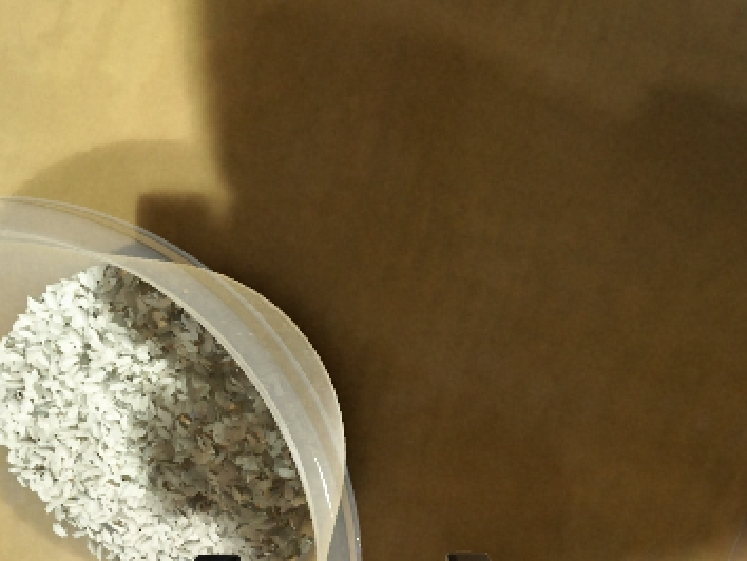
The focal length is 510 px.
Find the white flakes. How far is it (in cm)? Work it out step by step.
Pixel: (28, 384)
Endpoints: (24, 322), (36, 423)
Span in the image = √((36 - 24)² + (423 - 322)²) = 102 px
Actual span ≈ 3.2 cm
Distance = focal length · actual span / span in the image = 510 · 3.2 / 102 = 16.0 cm
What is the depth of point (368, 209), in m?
0.16
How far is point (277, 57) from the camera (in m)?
0.16
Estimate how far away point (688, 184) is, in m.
0.16
